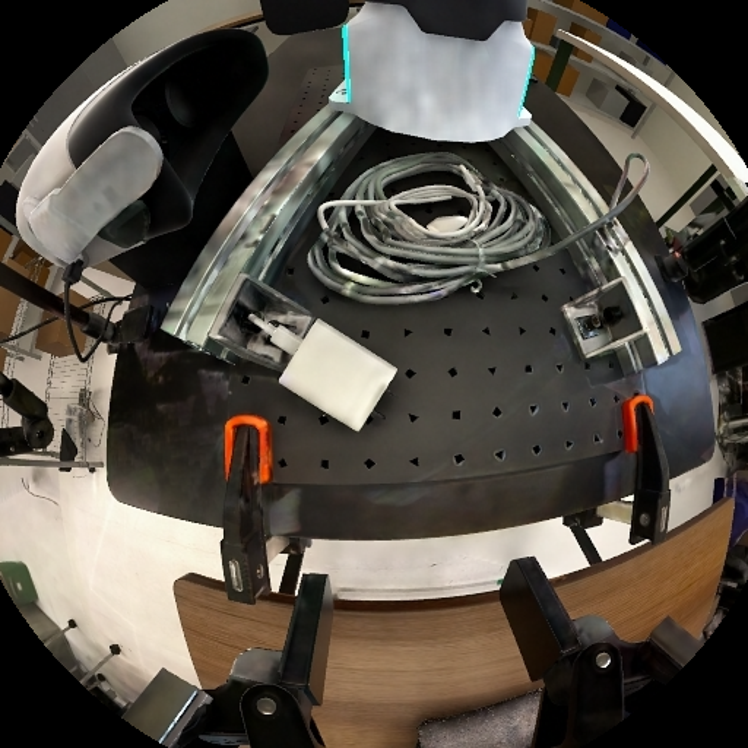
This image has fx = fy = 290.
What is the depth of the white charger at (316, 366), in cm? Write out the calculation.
Physical size ≈ 3.7 cm
Edge pixels: (299, 395), (339, 331)
Apparent size = √((339 − 299)² + (395 − 331)²) = 75 px
Depth = focal length × physical size ÷ apparent size = 290 × 3.7 ÷ 75 = 14.3 cm
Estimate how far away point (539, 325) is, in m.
0.174
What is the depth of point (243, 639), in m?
0.143
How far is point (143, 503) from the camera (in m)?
0.164
